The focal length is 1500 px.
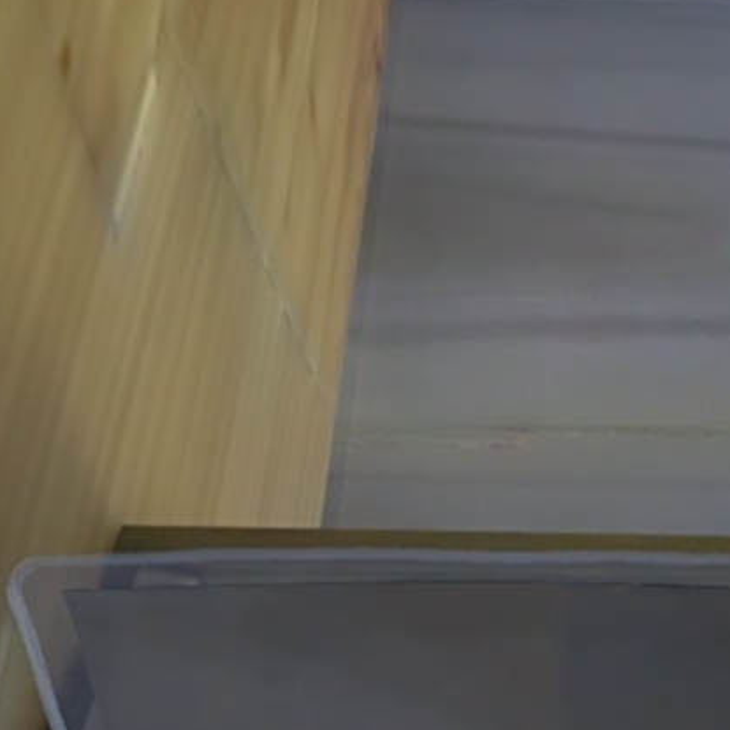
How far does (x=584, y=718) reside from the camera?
0.382 ft

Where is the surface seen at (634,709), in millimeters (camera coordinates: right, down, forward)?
(21, 27, 115)

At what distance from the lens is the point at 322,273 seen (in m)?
0.53

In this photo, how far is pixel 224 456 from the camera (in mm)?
393

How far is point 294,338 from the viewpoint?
1.591 feet

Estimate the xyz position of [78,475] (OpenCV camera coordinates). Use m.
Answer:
(-0.052, 0.021, 0.285)

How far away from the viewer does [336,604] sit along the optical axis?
0.368ft

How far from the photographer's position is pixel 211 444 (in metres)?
0.38

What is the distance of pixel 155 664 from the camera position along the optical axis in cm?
11.7

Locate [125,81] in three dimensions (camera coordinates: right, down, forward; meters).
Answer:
(-0.046, -0.055, 0.317)

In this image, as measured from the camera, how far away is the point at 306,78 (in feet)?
1.66

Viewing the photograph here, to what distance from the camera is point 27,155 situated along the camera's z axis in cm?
26.4
